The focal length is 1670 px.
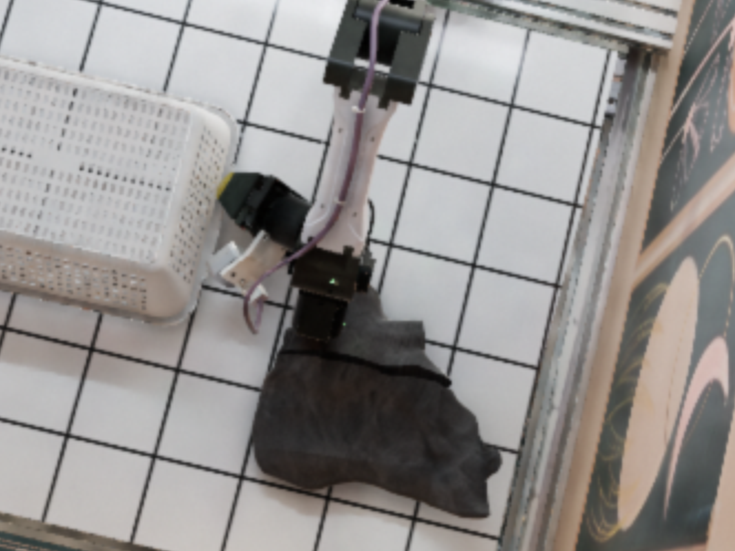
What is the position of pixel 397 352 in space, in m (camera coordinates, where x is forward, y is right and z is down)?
(1.876, 0.034, 0.087)

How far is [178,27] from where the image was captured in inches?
78.20

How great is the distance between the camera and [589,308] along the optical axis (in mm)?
1995

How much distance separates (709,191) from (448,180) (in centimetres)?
50.4

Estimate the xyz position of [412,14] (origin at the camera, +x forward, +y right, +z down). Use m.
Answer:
(1.671, 0.045, -0.261)

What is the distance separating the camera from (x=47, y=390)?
1.896 metres

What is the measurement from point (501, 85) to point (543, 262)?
0.220 m

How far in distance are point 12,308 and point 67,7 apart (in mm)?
363

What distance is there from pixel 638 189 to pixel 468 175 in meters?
0.208

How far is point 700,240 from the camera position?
1.491 meters

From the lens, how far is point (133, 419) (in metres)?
1.892

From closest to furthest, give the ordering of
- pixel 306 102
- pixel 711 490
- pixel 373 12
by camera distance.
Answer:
pixel 711 490, pixel 373 12, pixel 306 102

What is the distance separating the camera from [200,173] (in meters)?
1.863

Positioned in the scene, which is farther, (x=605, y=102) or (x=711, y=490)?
(x=605, y=102)

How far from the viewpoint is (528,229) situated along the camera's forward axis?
1.952 m

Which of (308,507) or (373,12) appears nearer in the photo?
(373,12)

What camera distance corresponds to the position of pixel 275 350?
1.913 m

